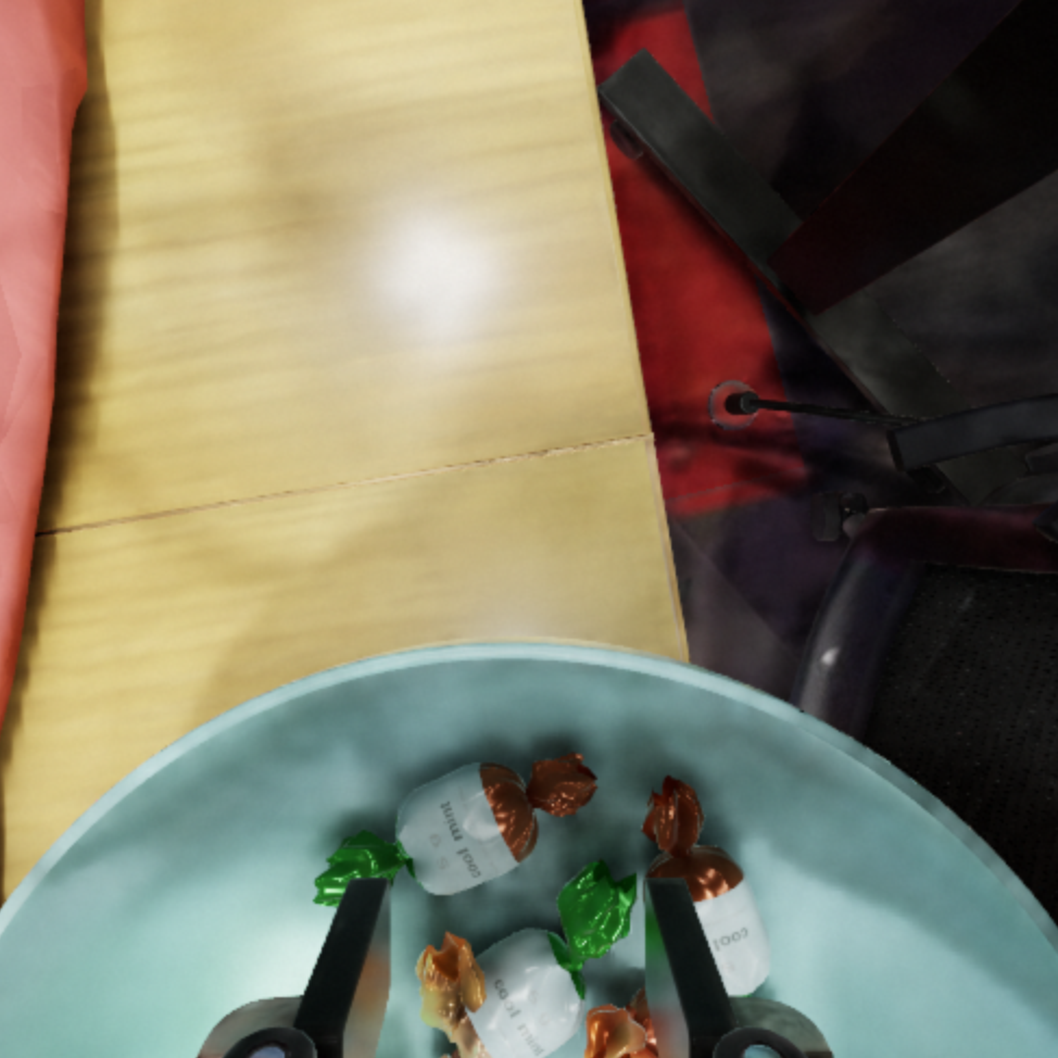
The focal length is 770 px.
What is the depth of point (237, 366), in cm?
17.4
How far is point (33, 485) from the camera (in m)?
0.163
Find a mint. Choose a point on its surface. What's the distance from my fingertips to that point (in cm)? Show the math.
Where the fingertips would meet: at (516, 921), depth ≈ 13.8 cm
Mint: at (457, 813), depth ≈ 15.3 cm
Forward = object depth − fingertip depth = 15.3 − 13.8 = 1.5 cm
Right of the fingertips ≈ -1.2 cm
Down from the fingertips ≈ -1.2 cm
Distance = √(forward² + right² + down²) = √(1.5² + (-1.2)² + (-1.2)²) = 2.3 cm
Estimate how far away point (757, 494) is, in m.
0.896
